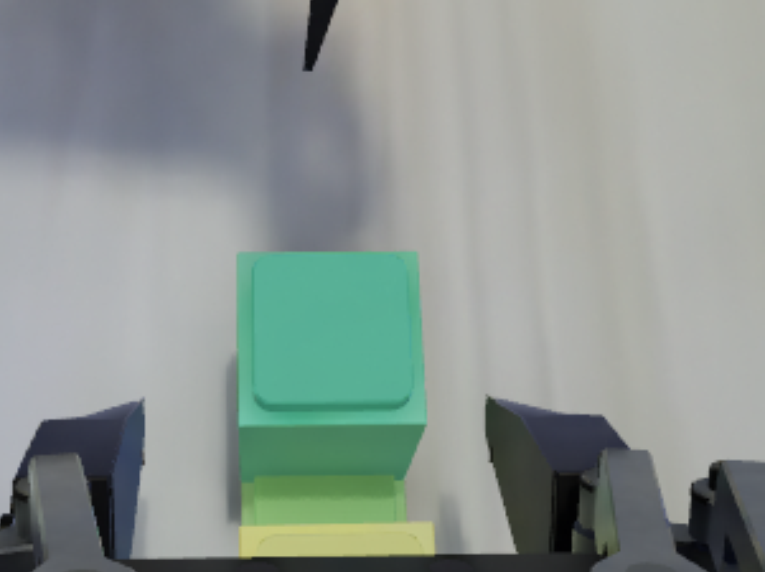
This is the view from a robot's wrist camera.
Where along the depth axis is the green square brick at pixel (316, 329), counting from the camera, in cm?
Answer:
23 centimeters or so.
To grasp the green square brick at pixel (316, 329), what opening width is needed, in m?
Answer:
Looks like 0.03 meters.
